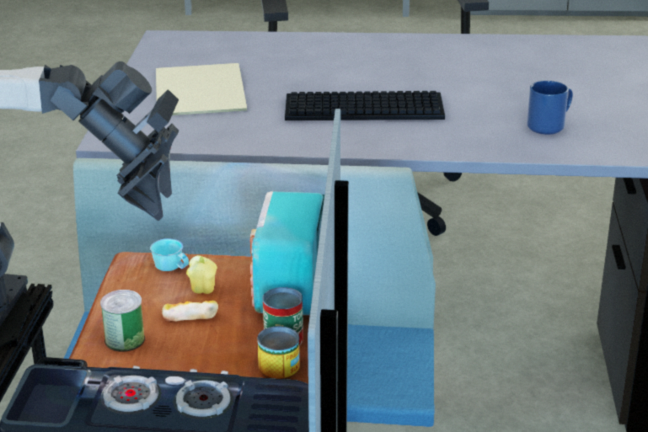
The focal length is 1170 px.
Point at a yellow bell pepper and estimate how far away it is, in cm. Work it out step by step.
Pixel: (200, 278)
Opposite edges: (198, 292), (203, 256)
Span in pixels = sqrt((203 - 198)^2 + (292 - 256)^2) = 36 px
Real span: about 6.8 cm
Depth = focal length * real span / span in pixels = 1170 * 6.8 / 36 = 221.0 cm
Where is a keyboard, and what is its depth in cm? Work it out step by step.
Pixel: (352, 106)
Opposite edges: (285, 105), (443, 105)
Span in pixels = 443 - 285 = 158 px
Real span: about 35.7 cm
Depth = focal length * real span / span in pixels = 1170 * 35.7 / 158 = 264.4 cm
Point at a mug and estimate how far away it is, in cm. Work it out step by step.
Pixel: (550, 112)
Opposite edges: (547, 134), (552, 80)
Span in pixels = sqrt((552 - 547)^2 + (134 - 80)^2) = 54 px
Real span: about 12.2 cm
Depth = focal length * real span / span in pixels = 1170 * 12.2 / 54 = 264.3 cm
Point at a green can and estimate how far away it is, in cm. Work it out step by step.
Pixel: (125, 320)
Opposite edges: (119, 289), (125, 351)
Span in pixels = sqrt((125 - 119)^2 + (351 - 289)^2) = 62 px
Real span: about 10.5 cm
Depth = focal length * real span / span in pixels = 1170 * 10.5 / 62 = 198.1 cm
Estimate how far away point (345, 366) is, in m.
2.031
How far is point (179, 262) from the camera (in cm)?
216.5
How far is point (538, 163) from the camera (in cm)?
242.0
